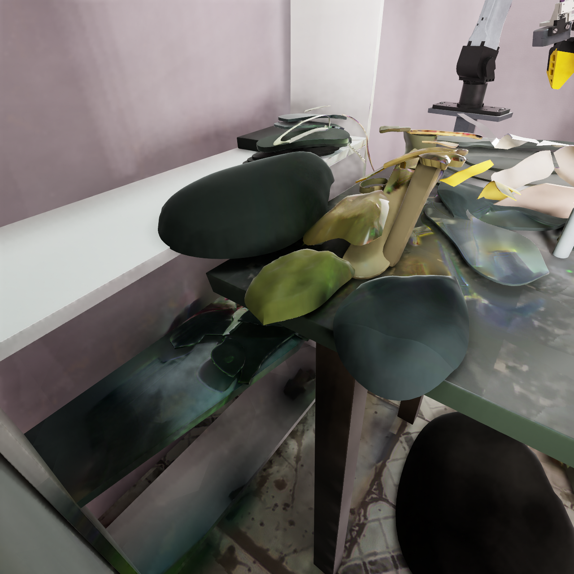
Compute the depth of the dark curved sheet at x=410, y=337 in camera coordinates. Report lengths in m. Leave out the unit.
0.273
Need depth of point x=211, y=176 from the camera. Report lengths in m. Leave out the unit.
0.484
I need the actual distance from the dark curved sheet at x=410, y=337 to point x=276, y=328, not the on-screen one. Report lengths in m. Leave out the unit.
0.530
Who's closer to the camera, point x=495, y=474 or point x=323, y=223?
point x=323, y=223
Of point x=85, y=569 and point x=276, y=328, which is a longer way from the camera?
point x=276, y=328
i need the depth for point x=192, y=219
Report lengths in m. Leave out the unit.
0.407
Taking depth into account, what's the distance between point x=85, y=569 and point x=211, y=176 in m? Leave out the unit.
0.474
